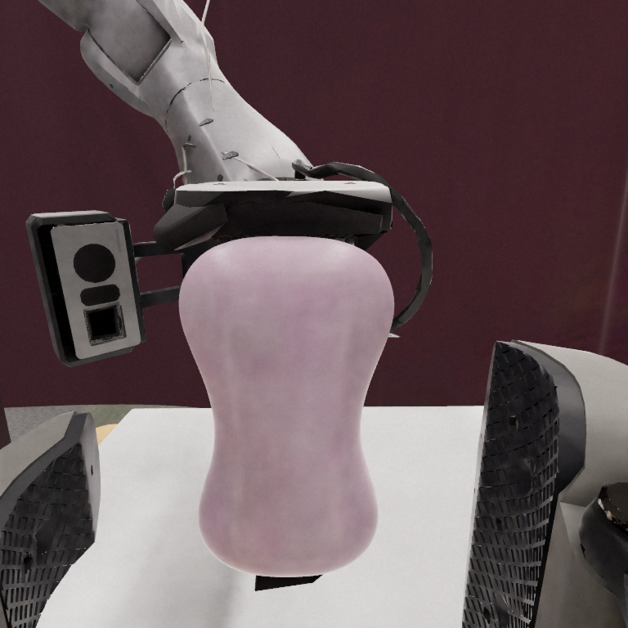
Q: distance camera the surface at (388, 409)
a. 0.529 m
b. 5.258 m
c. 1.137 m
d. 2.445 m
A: a
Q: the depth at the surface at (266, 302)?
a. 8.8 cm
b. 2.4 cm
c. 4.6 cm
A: a
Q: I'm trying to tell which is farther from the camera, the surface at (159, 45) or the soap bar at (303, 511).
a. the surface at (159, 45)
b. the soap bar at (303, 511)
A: a
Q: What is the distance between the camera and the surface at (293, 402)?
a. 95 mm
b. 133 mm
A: a
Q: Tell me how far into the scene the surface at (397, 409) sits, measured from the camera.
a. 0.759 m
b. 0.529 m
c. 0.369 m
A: b
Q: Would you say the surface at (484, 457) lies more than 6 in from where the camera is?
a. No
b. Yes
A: a
